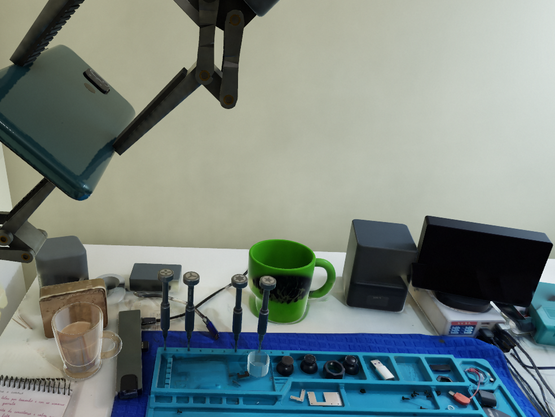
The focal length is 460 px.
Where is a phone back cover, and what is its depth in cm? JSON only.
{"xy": [76, 157], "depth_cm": 24.0}
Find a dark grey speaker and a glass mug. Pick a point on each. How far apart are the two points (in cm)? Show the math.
Dark grey speaker: at (379, 273), depth: about 68.3 cm
Glass mug: at (72, 341), depth: about 53.4 cm
Offset across the image: about 40.9 cm
Depth offset = 68.3 - 53.4 = 14.9 cm
Straight-line distance = sqrt(offset across the image^2 + depth offset^2) = sqrt(40.9^2 + 14.9^2) = 43.5 cm
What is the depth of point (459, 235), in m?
0.63
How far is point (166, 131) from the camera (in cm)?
77.3
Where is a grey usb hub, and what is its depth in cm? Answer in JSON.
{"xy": [127, 376], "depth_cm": 55.4}
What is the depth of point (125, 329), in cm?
63.0
